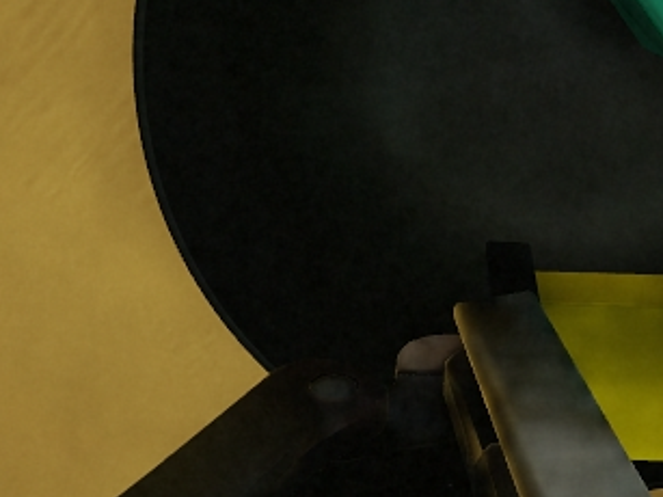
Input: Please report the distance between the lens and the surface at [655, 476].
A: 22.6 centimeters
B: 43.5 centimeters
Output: A
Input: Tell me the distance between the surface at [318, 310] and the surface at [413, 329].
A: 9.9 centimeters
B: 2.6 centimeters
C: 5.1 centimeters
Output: B
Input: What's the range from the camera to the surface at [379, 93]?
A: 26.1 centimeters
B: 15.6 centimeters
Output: A
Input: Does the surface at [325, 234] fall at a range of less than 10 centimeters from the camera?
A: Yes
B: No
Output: B
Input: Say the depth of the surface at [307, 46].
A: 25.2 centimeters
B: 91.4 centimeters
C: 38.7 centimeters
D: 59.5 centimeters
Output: A
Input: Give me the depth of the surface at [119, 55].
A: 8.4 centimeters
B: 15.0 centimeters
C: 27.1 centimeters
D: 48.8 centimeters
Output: C
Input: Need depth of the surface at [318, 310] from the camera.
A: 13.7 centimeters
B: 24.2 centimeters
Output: B
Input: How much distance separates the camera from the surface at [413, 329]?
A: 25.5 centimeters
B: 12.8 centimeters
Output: A
